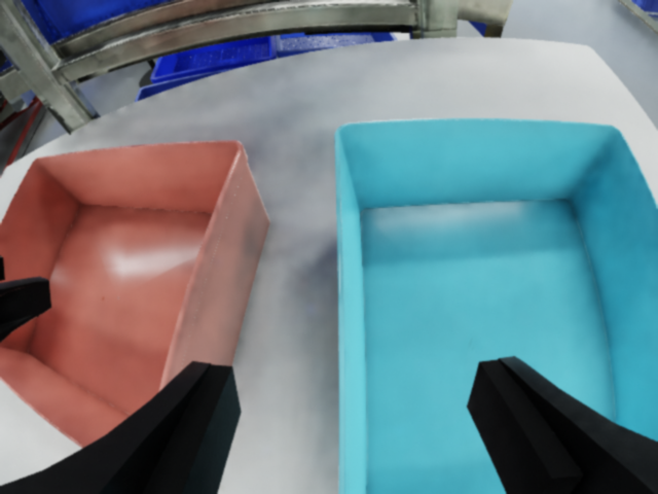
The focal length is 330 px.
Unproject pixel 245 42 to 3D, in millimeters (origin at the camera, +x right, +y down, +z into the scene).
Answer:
(-352, -856, 1196)

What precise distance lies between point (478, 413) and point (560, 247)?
24.7 centimetres

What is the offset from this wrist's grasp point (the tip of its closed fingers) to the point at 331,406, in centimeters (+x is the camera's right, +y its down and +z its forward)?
(-0.6, 8.2, 14.0)

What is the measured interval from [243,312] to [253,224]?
2.91 inches

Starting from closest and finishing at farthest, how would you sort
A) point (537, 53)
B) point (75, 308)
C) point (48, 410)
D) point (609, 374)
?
point (48, 410) < point (609, 374) < point (75, 308) < point (537, 53)

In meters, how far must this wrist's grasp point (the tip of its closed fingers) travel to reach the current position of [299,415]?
0.169

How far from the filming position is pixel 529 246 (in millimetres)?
262

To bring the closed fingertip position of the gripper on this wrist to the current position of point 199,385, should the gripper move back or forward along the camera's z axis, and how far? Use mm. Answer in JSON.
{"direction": "back", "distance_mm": 20}

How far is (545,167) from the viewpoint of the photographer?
9.48 inches

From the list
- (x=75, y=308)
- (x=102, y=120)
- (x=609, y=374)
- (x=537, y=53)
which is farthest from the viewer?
(x=102, y=120)

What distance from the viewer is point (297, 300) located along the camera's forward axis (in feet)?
0.912

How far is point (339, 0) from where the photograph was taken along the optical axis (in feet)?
1.312

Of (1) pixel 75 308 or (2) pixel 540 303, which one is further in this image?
(1) pixel 75 308

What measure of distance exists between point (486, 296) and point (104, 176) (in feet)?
1.296

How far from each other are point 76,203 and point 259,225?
30.3 cm

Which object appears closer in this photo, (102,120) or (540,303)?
(540,303)

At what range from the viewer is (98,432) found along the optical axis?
17.7cm

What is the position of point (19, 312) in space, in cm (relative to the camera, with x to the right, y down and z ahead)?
(-17.8, 3.8, 13.1)

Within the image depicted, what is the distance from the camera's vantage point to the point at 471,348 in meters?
0.236

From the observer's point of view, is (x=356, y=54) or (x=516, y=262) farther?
(x=356, y=54)

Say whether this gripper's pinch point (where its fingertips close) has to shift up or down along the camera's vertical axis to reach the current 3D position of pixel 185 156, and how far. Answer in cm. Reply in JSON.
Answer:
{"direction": "up", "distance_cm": 11.4}

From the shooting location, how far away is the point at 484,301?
0.250 meters

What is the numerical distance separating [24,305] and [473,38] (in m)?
0.597

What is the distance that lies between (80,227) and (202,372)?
40.8 cm

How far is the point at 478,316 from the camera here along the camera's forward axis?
0.805 feet

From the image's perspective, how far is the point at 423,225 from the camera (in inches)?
11.30

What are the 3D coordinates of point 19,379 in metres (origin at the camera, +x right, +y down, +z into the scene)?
(-0.283, 0.121, 0.195)
